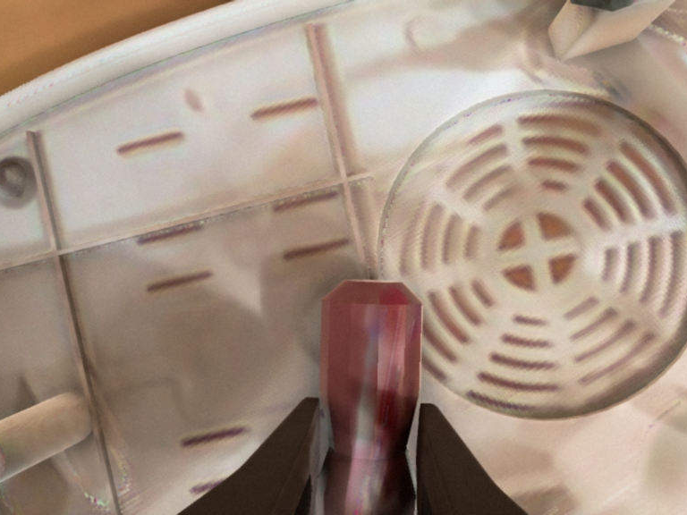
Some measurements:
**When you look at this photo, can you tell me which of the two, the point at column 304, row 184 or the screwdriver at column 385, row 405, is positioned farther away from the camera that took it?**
The point at column 304, row 184

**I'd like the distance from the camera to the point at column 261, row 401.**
Around 13.1 centimeters

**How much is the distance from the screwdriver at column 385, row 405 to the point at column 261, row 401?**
Around 3.6 centimeters

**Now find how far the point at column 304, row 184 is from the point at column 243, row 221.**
Around 1.7 centimeters

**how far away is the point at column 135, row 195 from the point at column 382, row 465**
Around 8.2 centimeters

